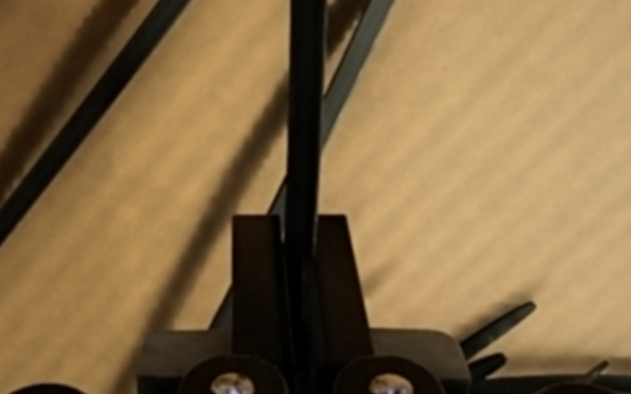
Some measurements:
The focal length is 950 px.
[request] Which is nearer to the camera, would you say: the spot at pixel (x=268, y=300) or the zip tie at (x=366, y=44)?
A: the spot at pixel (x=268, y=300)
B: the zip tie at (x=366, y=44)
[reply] A
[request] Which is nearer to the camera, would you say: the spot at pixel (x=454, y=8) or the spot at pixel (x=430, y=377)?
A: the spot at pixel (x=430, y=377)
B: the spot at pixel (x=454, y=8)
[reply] A
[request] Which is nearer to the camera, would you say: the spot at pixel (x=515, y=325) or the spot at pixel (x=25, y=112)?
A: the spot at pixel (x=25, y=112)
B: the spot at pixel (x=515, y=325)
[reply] A
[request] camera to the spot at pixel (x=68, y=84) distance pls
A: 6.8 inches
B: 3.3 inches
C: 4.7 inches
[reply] A
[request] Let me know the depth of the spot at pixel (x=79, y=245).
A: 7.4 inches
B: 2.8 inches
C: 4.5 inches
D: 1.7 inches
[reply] A
